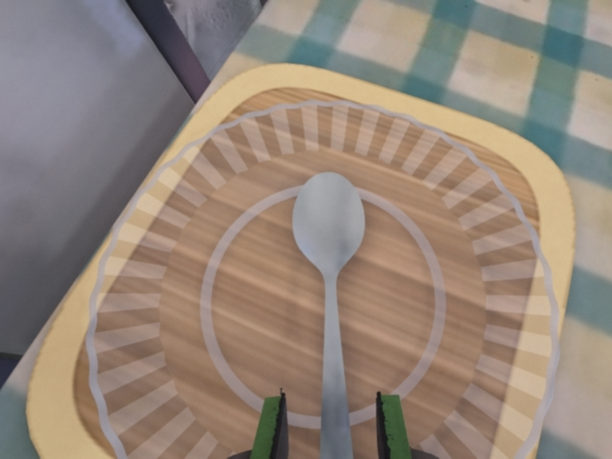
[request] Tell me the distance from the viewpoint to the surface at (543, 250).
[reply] Around 20.0 centimetres.
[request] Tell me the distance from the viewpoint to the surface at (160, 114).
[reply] Around 33.6 centimetres.
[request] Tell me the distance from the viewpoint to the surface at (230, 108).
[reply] Around 25.4 centimetres.
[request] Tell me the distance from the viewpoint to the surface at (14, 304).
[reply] Around 27.2 centimetres.
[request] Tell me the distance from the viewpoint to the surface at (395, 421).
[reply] Around 12.5 centimetres.
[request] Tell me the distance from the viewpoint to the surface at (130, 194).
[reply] Around 33.2 centimetres.
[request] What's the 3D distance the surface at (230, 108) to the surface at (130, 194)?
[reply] Around 13.8 centimetres.
